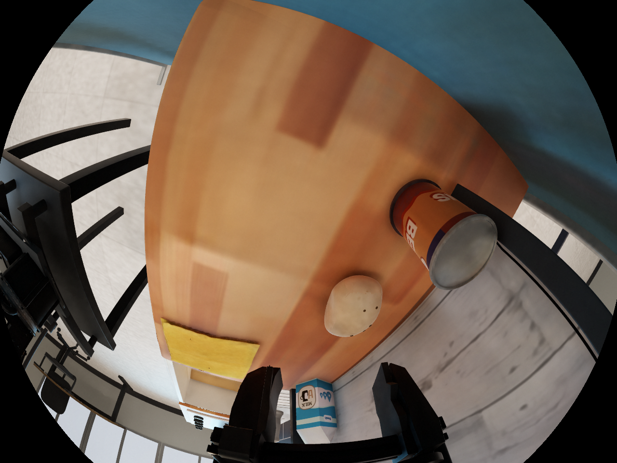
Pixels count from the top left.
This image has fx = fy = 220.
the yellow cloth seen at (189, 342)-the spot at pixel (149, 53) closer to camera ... the yellow cloth seen at (189, 342)
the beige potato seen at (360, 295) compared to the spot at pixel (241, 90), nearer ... the spot at pixel (241, 90)
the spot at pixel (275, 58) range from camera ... 91 mm
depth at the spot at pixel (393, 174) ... 126 mm
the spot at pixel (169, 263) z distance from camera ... 151 mm
